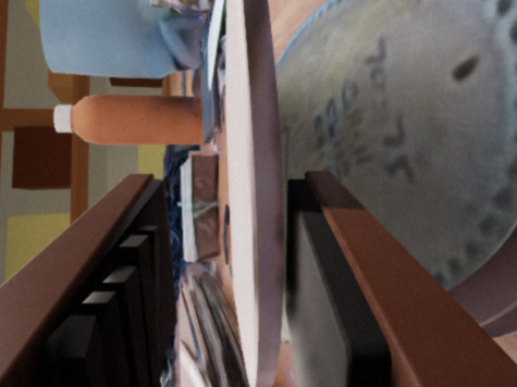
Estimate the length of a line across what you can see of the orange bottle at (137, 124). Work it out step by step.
Real size: about 7.4 cm
Edges: (137, 94), (137, 144)
Size in the image = 144 - 94 = 50 px
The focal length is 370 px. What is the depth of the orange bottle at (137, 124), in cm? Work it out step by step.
Depth = focal length * real size / size in the image = 370 * 7.4 / 50 = 54.8 cm
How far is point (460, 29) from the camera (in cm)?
9.6
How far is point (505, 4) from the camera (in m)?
0.08
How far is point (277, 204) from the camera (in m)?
0.05
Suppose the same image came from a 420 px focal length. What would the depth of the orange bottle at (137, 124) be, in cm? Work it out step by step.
Depth = focal length * real size / size in the image = 420 * 7.4 / 50 = 62.2 cm
